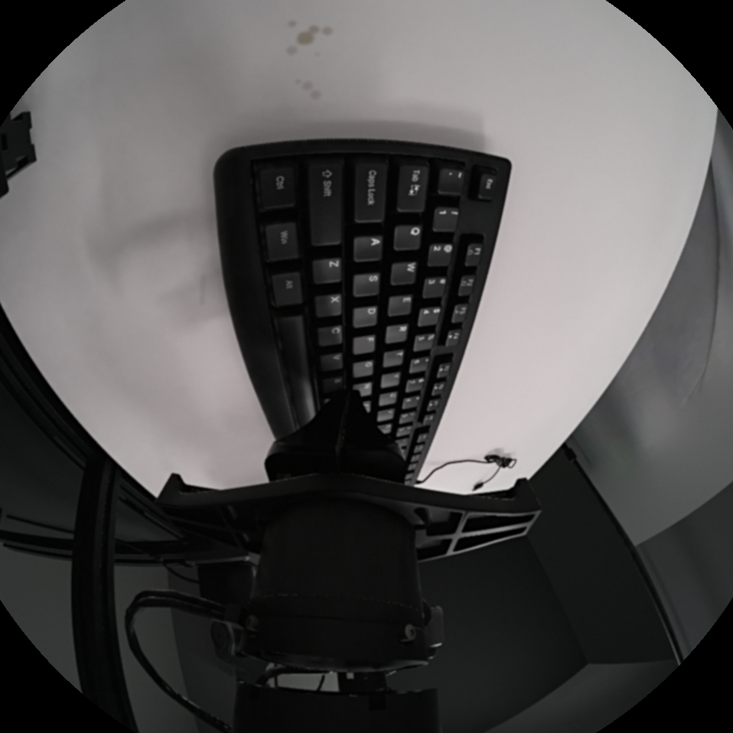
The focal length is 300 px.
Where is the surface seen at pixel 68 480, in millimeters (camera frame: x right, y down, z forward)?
(-338, 131, 201)

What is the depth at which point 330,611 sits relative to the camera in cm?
5.6

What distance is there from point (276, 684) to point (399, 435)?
1.525 ft

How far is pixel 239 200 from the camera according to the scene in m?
0.103

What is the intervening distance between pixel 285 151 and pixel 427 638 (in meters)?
0.234

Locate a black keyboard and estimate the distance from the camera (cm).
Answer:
[393,283], 14.5 cm

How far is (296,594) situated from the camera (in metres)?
0.060

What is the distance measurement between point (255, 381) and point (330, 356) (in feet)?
0.172

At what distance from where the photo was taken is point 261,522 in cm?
10.0

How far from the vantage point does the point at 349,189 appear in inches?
4.37

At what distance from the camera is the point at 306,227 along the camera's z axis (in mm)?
117

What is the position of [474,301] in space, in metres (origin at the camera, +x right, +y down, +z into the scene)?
(0.067, -0.040, 0.175)

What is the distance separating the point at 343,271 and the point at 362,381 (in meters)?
0.074

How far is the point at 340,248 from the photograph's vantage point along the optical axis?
13.1 cm

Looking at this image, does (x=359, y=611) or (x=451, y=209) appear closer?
(x=359, y=611)

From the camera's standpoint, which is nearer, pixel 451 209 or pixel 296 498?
pixel 296 498

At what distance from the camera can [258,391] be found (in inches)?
7.27

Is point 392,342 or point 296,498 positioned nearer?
point 296,498
